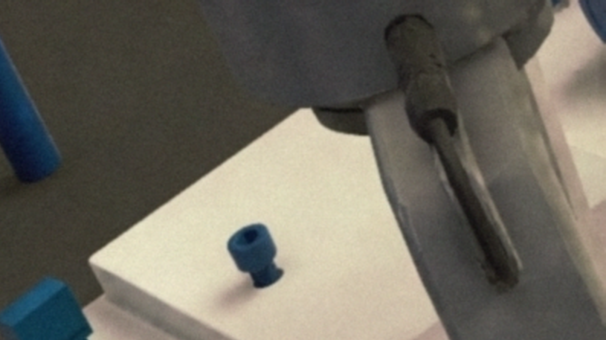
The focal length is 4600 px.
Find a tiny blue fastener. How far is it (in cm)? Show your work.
Location: (257, 241)
Edges: (236, 266), (276, 247)
Apparent size = sqrt((276 - 236)**2 + (266 - 247)**2) = 44 px
True size ~ 1.2 cm
Distance = focal length * true size / apparent size = 4600 * 1.2 / 44 = 125.5 cm
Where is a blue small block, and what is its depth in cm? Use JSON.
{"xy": [46, 320], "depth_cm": 131.4}
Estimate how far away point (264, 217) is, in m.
1.320
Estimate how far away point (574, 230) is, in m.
1.013
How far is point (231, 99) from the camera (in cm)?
143.9
